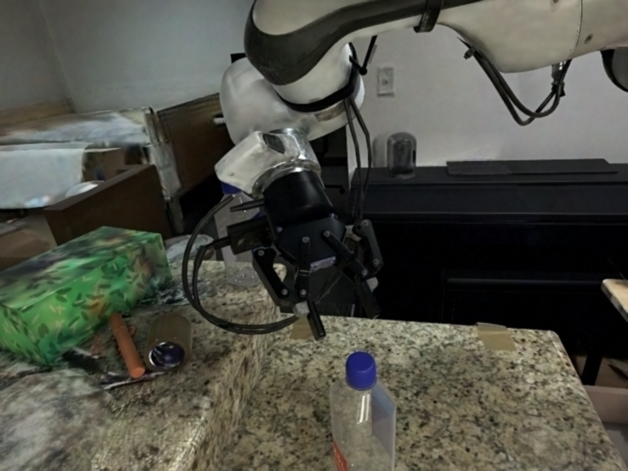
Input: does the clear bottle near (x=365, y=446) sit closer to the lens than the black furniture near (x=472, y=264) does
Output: Yes.
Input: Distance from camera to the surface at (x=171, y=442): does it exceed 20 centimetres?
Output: Yes.
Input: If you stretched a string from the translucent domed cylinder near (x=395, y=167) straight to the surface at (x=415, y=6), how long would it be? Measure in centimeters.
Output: 125.1 centimetres.
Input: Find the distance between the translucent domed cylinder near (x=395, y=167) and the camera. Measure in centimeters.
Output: 156.4 centimetres.
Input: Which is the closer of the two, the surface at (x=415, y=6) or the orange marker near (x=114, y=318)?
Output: The surface at (x=415, y=6).
